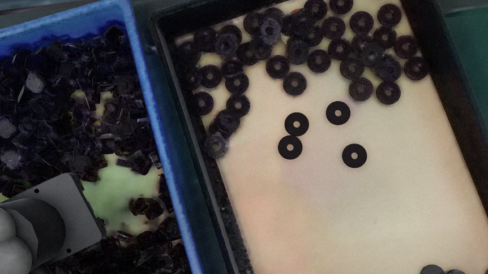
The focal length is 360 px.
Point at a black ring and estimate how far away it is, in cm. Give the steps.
Position in the image: (348, 160)
Edge pixels: (343, 150), (365, 161)
Size in pixels = √((365 − 343)² + (161 − 150)²) = 25 px
Physical size ≈ 2.9 cm
Distance = focal length × physical size ÷ size in pixels = 360 × 2.9 ÷ 25 = 41.8 cm
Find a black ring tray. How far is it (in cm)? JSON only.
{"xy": [423, 161], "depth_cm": 42.7}
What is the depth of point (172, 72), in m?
0.418
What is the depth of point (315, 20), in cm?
43.7
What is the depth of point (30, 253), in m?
0.259
